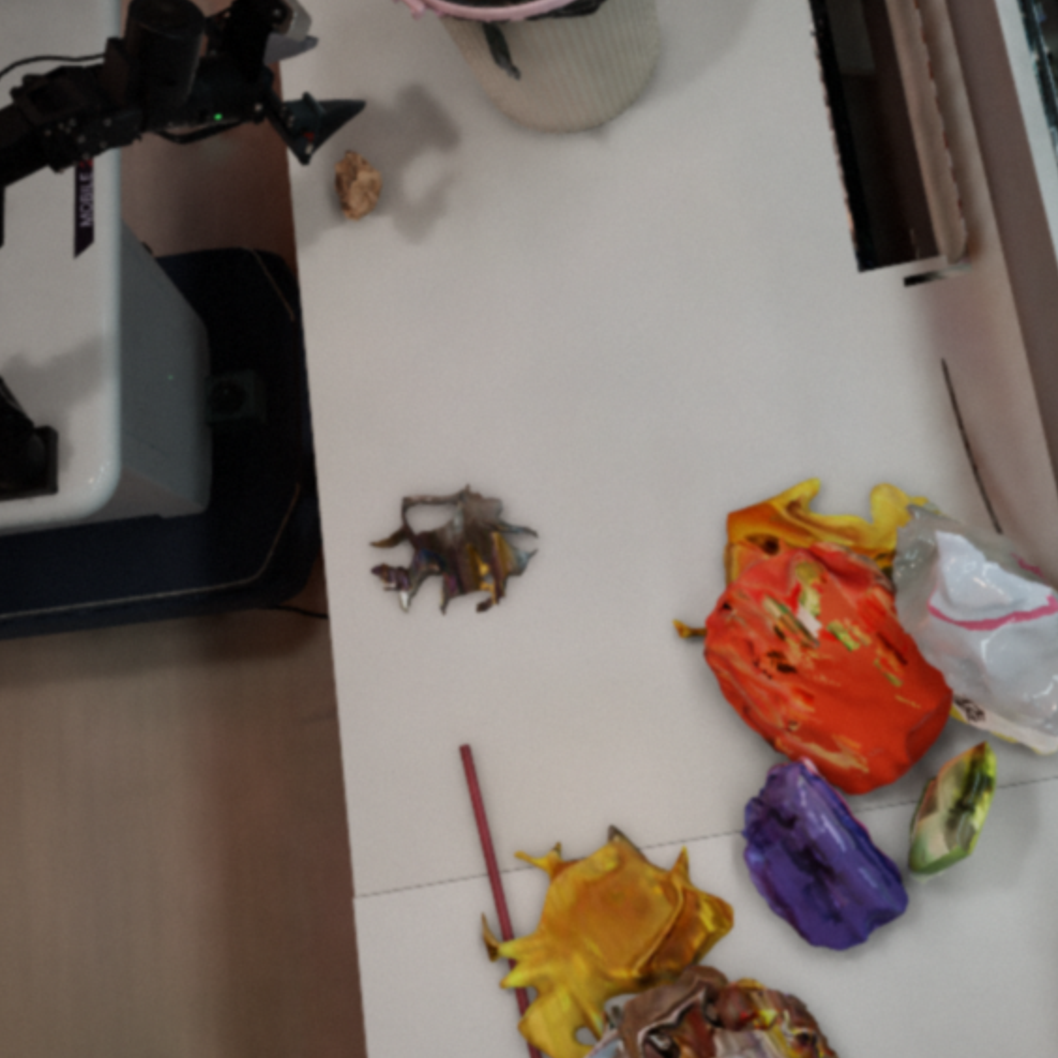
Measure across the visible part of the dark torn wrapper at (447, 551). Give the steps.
True span ≈ 12.9 cm
Endpoints: (401, 516), (505, 596)
Span in pixels = sqrt((505 - 401)^2 + (596 - 516)^2) = 131 px
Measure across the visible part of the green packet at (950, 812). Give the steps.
True span ≈ 12.9 cm
Endpoints: (924, 883), (976, 744)
Span in pixels = sqrt((976 - 924)^2 + (883 - 744)^2) = 148 px
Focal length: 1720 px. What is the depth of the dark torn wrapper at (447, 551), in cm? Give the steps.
Depth = focal length * true span / span in pixels = 1720 * 12.9 / 131 = 169.4 cm
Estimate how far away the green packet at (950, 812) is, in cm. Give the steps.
Depth = focal length * true span / span in pixels = 1720 * 12.9 / 148 = 149.9 cm
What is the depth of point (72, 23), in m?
1.88
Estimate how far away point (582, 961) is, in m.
1.48
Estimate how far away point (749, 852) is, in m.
1.46
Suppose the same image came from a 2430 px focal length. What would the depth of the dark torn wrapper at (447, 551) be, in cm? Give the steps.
Depth = focal length * true span / span in pixels = 2430 * 12.9 / 131 = 239.3 cm
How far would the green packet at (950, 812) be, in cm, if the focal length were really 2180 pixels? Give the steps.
Depth = focal length * true span / span in pixels = 2180 * 12.9 / 148 = 190.0 cm
